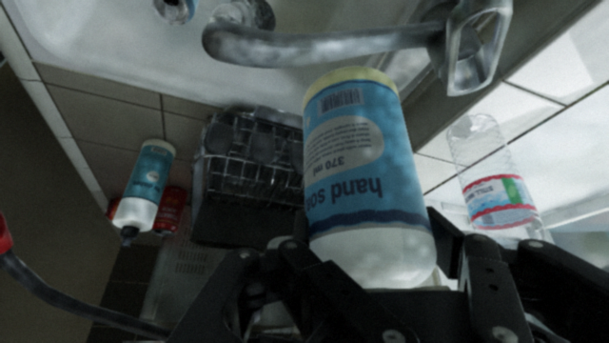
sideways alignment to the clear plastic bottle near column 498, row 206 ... Right: 7 in.
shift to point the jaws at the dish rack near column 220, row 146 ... Left: 6 in, up: 0 in.
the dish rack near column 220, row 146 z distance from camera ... 15 in.
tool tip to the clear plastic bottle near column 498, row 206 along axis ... 5 in.
